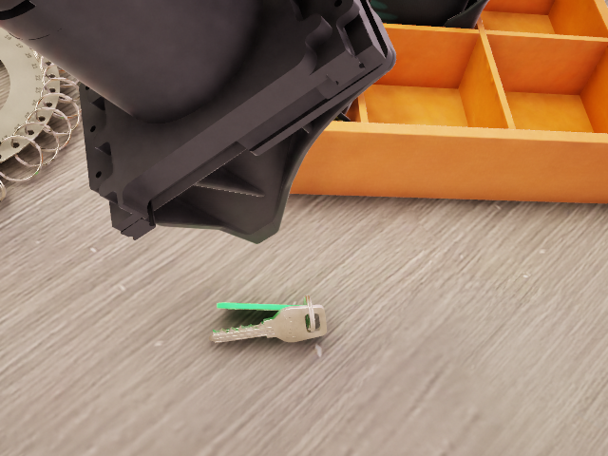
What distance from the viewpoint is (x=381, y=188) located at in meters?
0.431

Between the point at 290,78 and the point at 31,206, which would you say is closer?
the point at 290,78

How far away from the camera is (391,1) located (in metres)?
0.452

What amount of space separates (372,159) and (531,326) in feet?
0.391

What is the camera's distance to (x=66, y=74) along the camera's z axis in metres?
0.464

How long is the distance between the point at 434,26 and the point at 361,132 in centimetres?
11.2

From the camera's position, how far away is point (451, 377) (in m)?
0.376

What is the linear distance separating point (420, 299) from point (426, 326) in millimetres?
16

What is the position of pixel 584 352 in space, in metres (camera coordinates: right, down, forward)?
(0.142, 0.063, 0.394)

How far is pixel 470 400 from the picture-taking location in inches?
14.55

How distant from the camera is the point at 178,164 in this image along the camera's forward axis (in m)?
0.224

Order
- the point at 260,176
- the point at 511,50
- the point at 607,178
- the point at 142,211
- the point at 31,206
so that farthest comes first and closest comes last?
the point at 511,50 > the point at 607,178 > the point at 31,206 > the point at 260,176 > the point at 142,211

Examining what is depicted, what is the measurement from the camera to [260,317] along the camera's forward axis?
1.253 feet

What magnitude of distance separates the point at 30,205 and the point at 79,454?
139 millimetres

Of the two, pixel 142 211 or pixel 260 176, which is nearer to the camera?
pixel 142 211

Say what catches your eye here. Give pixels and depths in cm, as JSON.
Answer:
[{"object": "green plastic key tag", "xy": [242, 305], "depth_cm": 36.1}]

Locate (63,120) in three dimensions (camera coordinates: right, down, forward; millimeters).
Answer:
(-137, -61, 442)

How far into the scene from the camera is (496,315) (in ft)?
1.314
